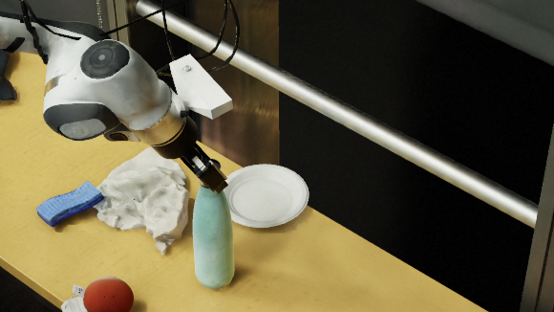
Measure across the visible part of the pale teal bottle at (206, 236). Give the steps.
Actual span: about 6.7 cm
Edge pixels: (192, 236), (232, 236)
Span in the image = 232 - 192 = 40 px
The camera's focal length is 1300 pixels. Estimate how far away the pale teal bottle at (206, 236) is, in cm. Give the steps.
Distance from the camera = focal length * actual span / span in the image = 1300 * 6.7 / 40 = 217.8 cm
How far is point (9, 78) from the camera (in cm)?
268.0
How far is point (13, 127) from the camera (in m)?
2.567
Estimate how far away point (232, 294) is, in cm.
225.1
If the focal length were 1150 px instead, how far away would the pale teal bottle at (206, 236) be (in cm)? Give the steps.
Distance from the camera = focal length * actual span / span in the image = 1150 * 6.7 / 40 = 192.6 cm
